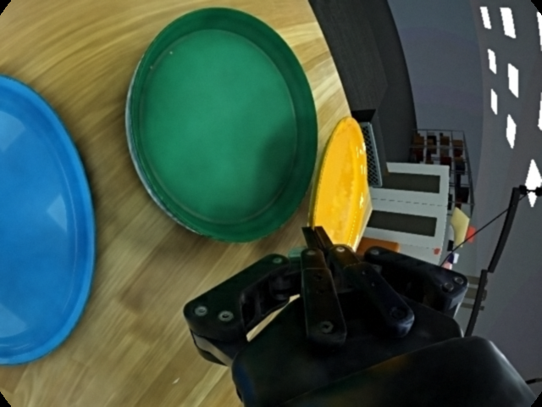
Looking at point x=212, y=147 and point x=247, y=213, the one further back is point x=247, y=213.
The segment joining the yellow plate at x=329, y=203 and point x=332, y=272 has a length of 92 mm.
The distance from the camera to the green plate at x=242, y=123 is 177 mm.
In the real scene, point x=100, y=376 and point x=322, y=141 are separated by 364 mm, point to point.
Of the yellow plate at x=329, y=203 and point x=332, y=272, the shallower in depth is point x=332, y=272.
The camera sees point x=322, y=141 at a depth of 305 mm.
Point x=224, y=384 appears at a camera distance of 207 mm.
